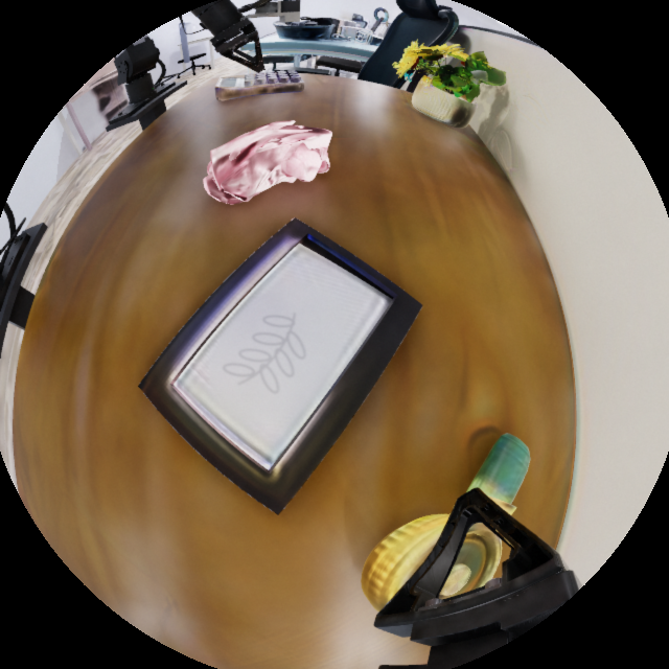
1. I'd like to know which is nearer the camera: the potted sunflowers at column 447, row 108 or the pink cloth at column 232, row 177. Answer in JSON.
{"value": "pink cloth"}
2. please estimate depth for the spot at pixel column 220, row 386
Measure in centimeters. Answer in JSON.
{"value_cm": 12.0}
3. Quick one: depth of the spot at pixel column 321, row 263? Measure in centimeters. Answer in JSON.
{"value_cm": 15.1}
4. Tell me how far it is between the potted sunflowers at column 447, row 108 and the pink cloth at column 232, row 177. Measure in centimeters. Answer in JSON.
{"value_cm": 40.2}
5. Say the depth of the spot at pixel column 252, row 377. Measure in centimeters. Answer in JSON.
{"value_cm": 12.4}
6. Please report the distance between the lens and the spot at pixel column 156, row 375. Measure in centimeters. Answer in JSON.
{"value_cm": 11.3}
